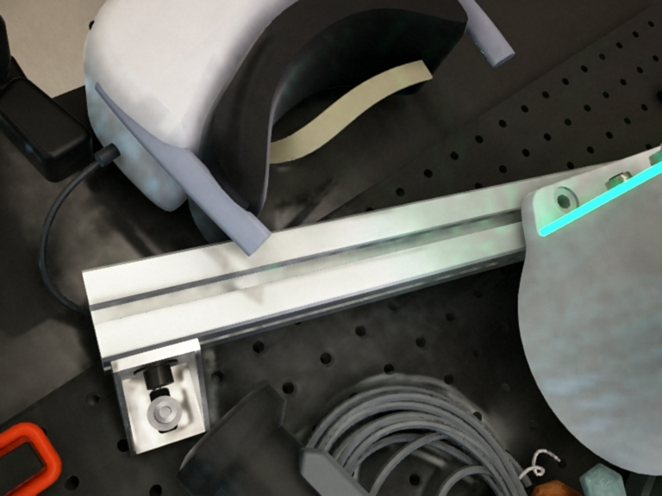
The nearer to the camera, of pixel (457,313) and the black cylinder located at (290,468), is the black cylinder located at (290,468).
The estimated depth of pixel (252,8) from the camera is 0.287 metres.
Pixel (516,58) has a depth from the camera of 0.453 metres.
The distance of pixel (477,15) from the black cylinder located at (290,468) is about 0.264 metres.
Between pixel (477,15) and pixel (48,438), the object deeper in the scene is pixel (477,15).
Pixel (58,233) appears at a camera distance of 0.304 metres.
